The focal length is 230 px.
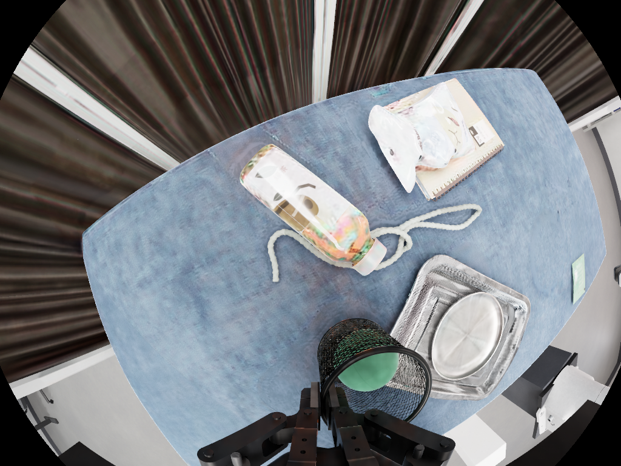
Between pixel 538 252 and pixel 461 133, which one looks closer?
pixel 461 133

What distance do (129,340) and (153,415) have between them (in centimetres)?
15.6

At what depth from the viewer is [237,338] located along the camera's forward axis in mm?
273

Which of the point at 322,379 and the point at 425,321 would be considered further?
the point at 425,321

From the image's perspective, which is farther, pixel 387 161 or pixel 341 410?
pixel 387 161

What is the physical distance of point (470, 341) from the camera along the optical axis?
0.265 m

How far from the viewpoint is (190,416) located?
0.261 metres

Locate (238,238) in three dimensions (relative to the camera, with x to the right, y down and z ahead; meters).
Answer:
(-0.091, 0.007, 0.284)

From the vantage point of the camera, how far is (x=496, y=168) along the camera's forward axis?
29.0cm

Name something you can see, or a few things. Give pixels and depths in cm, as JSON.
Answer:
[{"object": "round dish", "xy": [453, 338], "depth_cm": 26.7}, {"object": "braided cord", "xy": [388, 262], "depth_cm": 27.3}, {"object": "black mesh pen cup", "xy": [328, 358], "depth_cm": 17.0}, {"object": "white snack bag", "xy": [399, 134], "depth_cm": 24.1}, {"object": "drink bottle", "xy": [347, 243], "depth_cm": 22.4}]

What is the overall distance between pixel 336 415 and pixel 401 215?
0.243m

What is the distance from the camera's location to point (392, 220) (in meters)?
0.284

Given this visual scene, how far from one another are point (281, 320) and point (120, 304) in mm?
272

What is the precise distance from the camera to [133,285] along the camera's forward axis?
11.01 inches

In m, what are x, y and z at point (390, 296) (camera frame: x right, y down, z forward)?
(0.101, 0.081, 0.277)

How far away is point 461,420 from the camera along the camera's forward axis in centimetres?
25.5

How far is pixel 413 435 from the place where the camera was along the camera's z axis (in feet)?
0.261

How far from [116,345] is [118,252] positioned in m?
0.167
